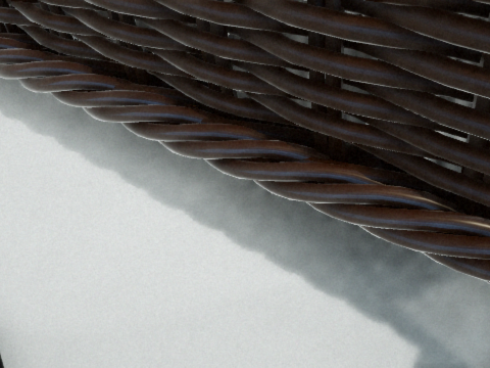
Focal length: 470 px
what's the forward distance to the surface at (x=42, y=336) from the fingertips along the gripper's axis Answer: About 1.2 cm.
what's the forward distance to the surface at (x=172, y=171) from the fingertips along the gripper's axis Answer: About 4.4 cm.
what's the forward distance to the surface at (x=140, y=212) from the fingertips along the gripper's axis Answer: About 3.5 cm.
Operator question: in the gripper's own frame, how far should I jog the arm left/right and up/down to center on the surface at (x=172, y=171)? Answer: You'd move 2.3 cm left and 1.6 cm up.
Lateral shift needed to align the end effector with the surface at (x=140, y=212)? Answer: Probably 2.9 cm left.
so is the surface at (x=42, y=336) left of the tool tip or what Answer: yes
